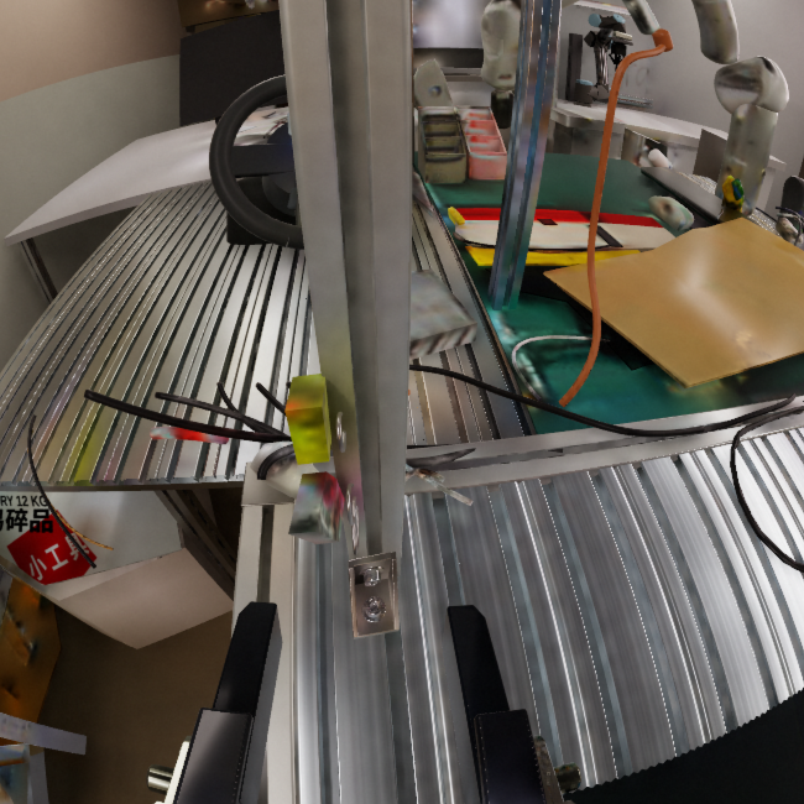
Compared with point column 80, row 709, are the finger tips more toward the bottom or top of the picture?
top
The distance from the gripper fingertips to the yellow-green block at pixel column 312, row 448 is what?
6.4 cm
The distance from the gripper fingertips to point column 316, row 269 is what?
9.9 cm
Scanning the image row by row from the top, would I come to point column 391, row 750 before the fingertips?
no
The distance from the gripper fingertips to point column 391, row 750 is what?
15.1 cm
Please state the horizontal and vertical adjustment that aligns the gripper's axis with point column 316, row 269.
left 1.2 cm; up 8.8 cm
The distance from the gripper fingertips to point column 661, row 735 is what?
22.4 cm
